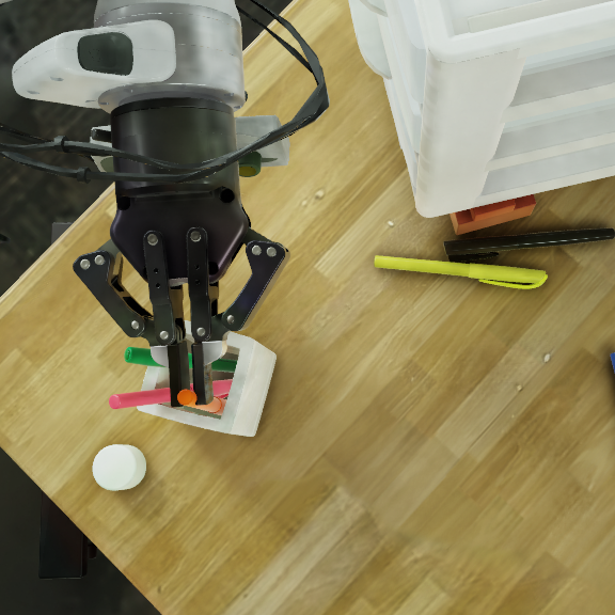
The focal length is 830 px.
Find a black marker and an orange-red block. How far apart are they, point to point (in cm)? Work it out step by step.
Black marker: pixel (507, 242), depth: about 66.0 cm
Orange-red block: pixel (467, 221), depth: about 64.3 cm
Difference across the image: about 3.7 cm
Depth difference = 66.0 - 64.3 = 1.7 cm
Total distance = sqrt(difference across the image^2 + depth difference^2) = sqrt(3.7^2 + 1.7^2) = 4.1 cm
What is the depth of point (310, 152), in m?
0.694
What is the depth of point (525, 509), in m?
0.636
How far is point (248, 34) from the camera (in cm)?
153.8
